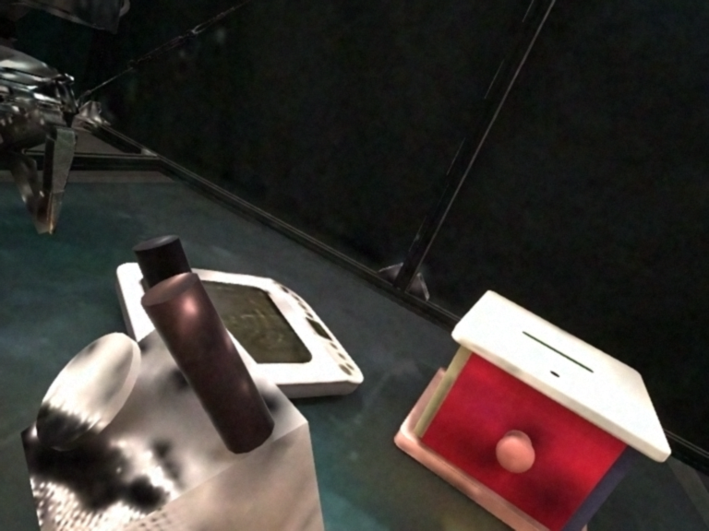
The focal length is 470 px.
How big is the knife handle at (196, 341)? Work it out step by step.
True size: about 5.6 cm
Opposite edges: (164, 280), (253, 449)
Size in the image = sqrt((253 - 164)^2 + (449 - 280)^2) = 191 px
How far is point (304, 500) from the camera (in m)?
0.176
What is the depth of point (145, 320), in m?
0.325
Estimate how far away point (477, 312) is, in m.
0.379
